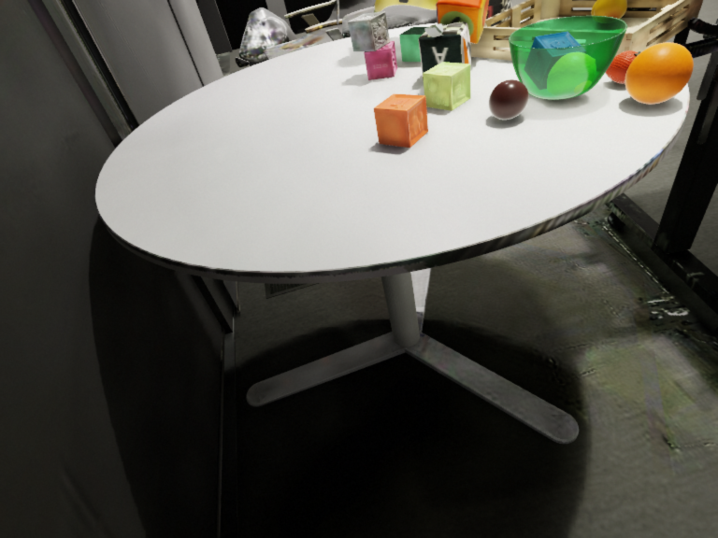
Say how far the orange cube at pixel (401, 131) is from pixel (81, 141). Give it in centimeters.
about 65.7 cm
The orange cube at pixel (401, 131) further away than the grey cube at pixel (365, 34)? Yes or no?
no
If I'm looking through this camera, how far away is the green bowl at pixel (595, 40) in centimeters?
about 63.3 cm
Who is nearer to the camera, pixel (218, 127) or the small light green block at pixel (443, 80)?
the small light green block at pixel (443, 80)
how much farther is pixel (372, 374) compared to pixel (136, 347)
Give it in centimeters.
about 39.4 cm
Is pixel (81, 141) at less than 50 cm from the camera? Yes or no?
no
